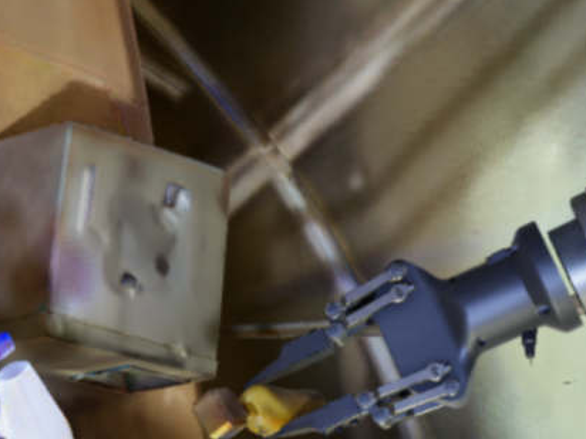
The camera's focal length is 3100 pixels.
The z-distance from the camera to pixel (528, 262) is 1.81 metres.
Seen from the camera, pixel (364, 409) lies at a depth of 1.83 metres.
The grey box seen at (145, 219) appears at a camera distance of 2.02 metres.
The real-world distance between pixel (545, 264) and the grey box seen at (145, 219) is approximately 0.33 metres.
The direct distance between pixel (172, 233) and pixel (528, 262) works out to 0.32 metres.
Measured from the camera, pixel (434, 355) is 1.83 metres away.
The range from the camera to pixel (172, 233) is 2.04 metres.
